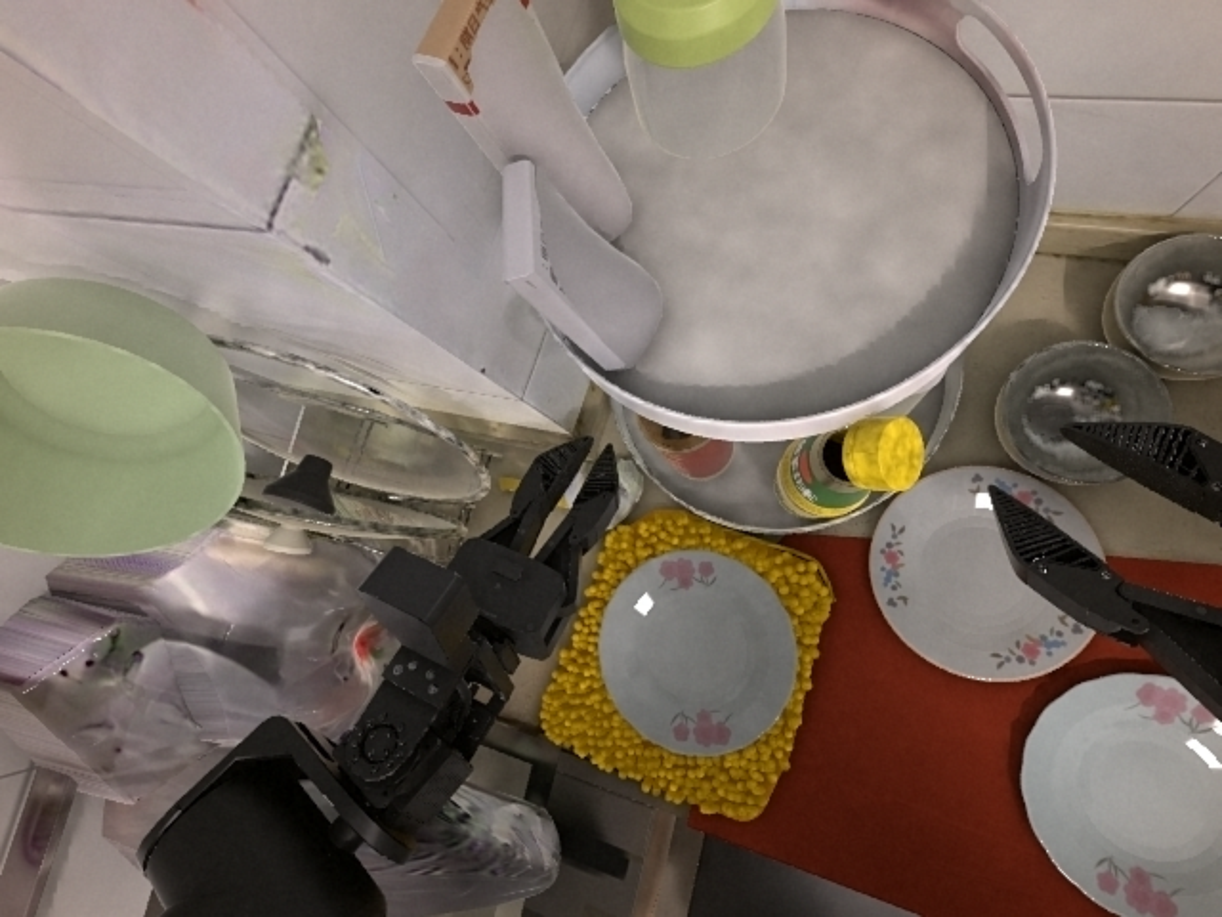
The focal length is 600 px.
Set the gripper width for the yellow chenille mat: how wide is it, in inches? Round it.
8 inches
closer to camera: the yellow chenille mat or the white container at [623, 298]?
the white container
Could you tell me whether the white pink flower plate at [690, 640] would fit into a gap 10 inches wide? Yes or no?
yes
